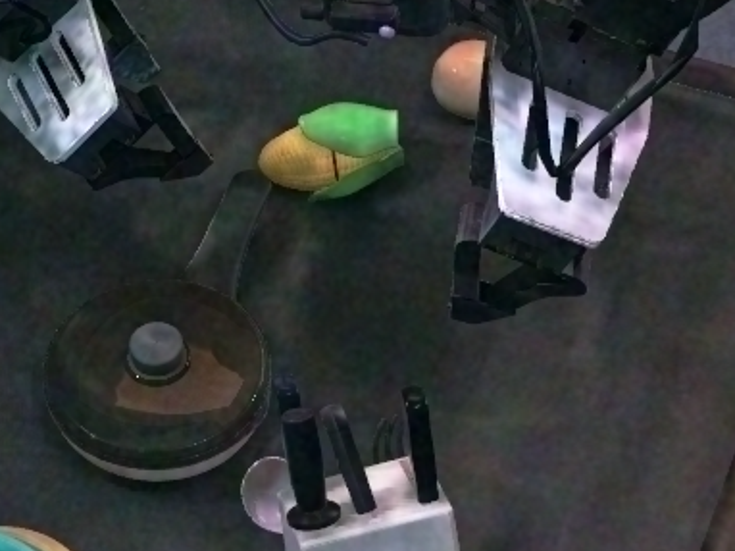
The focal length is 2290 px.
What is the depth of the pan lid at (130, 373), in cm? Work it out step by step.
True size ≈ 11.4 cm
Opposite edges: (42, 373), (270, 373)
Apparent size = 270 − 42 = 228 px
Depth = focal length × true size / apparent size = 2290 × 11.4 / 228 = 114.5 cm
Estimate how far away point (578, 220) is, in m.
0.84
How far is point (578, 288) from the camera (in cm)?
88.9
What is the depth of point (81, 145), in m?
1.03
